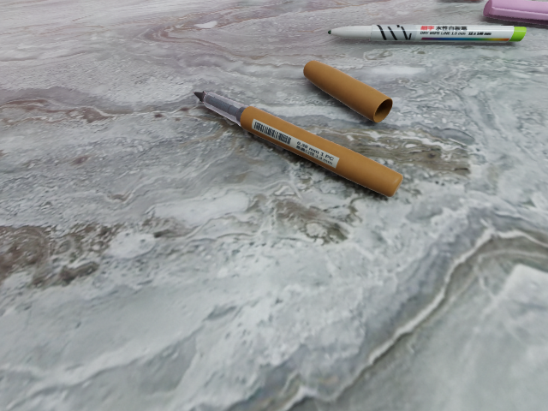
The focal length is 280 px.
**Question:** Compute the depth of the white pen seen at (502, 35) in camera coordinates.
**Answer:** 18.7 cm

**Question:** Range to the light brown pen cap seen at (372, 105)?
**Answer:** 13.5 cm

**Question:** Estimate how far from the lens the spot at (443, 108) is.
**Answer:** 14.9 cm

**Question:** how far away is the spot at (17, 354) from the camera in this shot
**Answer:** 8.1 cm

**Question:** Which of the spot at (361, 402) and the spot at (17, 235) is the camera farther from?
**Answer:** the spot at (17, 235)

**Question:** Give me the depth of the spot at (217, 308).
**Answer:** 8.6 cm

